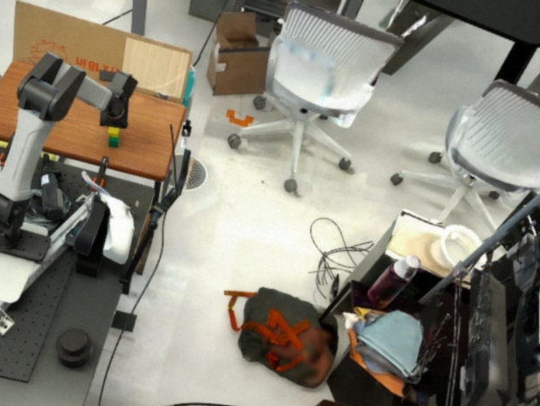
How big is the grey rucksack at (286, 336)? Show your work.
Physical span ≈ 47.1 cm
Edge pixels: (229, 316), (335, 354)
Span in the image = sqrt((335 - 229)^2 + (354 - 316)^2) = 113 px
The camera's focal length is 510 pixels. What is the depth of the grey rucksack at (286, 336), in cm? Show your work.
Distance = focal length * physical span / span in the image = 510 * 47.1 / 113 = 212.6 cm
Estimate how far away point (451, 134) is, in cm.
250.7
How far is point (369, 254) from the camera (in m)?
2.179
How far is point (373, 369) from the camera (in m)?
1.696
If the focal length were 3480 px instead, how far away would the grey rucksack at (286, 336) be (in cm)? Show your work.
Distance = focal length * physical span / span in the image = 3480 * 47.1 / 113 = 1450.5 cm
